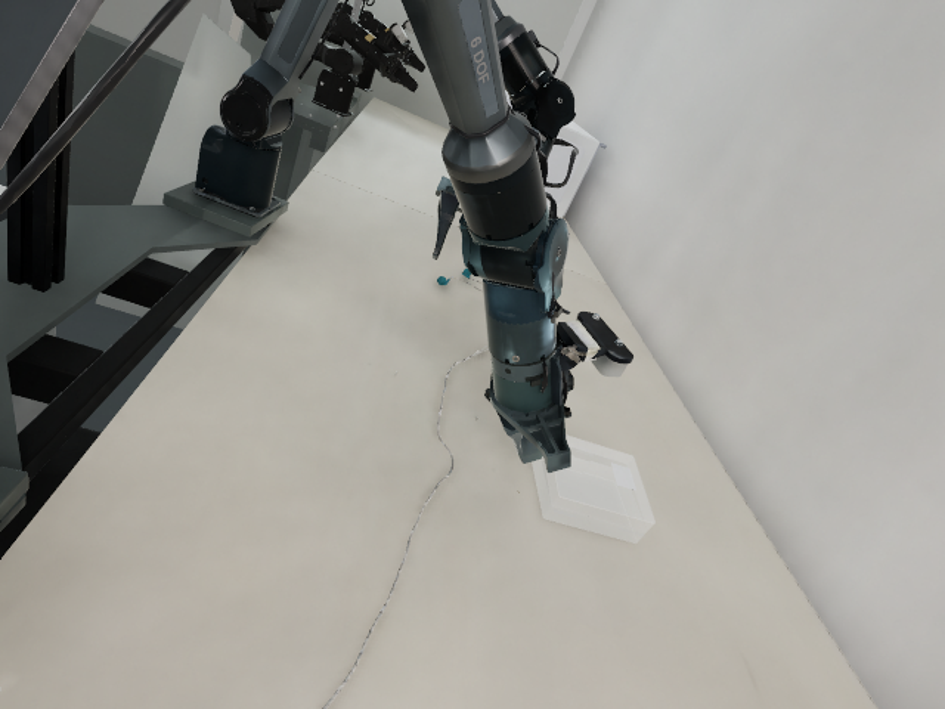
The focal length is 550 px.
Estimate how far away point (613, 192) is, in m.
1.431
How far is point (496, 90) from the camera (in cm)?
29.5
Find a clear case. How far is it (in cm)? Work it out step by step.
Location: (598, 473)
Opposite edges: (533, 470), (649, 502)
Span in pixels = √((649 - 533)² + (502 - 470)²) = 120 px
Physical span ≈ 12.0 cm
Depth = focal length · physical span / span in pixels = 550 · 12.0 / 120 = 55.0 cm
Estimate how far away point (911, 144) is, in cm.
64.4
